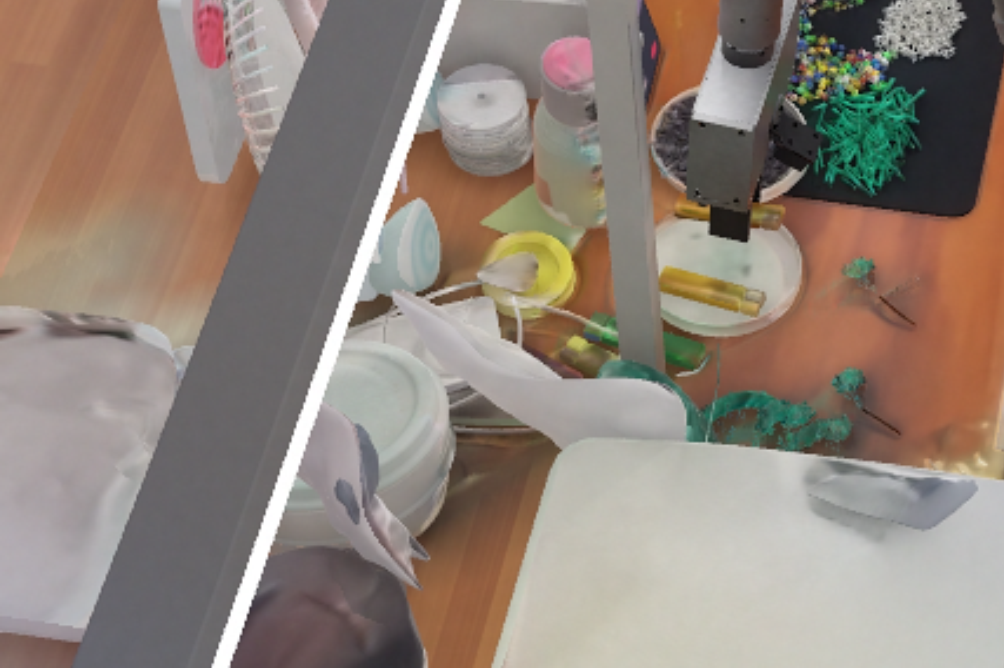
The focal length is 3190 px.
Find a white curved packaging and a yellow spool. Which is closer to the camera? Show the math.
White curved packaging: at (628, 408), depth ~ 202.5 cm
Yellow spool: at (537, 262), depth ~ 227.7 cm
Depths: 202.5 < 227.7
Closer: white curved packaging
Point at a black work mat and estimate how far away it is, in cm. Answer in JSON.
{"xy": [974, 64], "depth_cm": 240.1}
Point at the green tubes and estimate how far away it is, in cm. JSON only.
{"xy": [882, 125], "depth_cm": 235.7}
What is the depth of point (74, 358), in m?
2.132
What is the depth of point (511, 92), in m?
2.340
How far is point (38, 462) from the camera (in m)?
2.070
